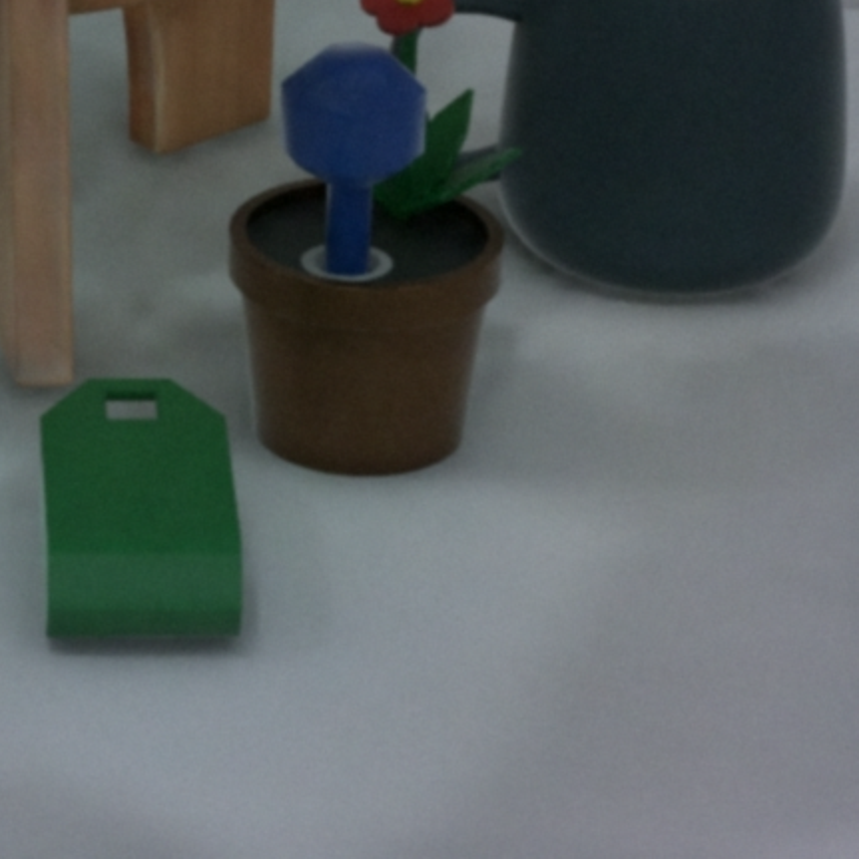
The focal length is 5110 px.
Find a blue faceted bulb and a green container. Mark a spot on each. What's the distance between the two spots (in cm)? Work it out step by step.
Blue faceted bulb: pixel (353, 144), depth ≈ 120.1 cm
Green container: pixel (104, 565), depth ≈ 114.9 cm
Gap across the image ≈ 11.3 cm
Depth gap = 120.1 − 114.9 = 5.2 cm
Total distance = √(gap across the image² + depth gap²) = √(11.3² + 5.2²) = 12.4 cm
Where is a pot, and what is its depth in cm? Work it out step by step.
Pixel: (405, 357)
Opposite edges: (227, 255), (494, 295)
Apparent size = √((494 − 227)² + (295 − 255)²) = 270 px
Real size ≈ 6.5 cm
Depth = focal length × real size ÷ apparent size = 5110 × 6.5 ÷ 270 = 123.0 cm
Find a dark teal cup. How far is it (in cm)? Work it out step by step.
Pixel: (670, 150)
Opposite edges: (504, 90), (846, 90)
Apparent size = 846 − 504 = 342 px
Real size ≈ 8.9 cm
Depth = focal length × real size ÷ apparent size = 5110 × 8.9 ÷ 342 = 133.0 cm
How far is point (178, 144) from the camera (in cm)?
141.3
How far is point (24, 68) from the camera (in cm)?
124.1
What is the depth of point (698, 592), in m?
1.190
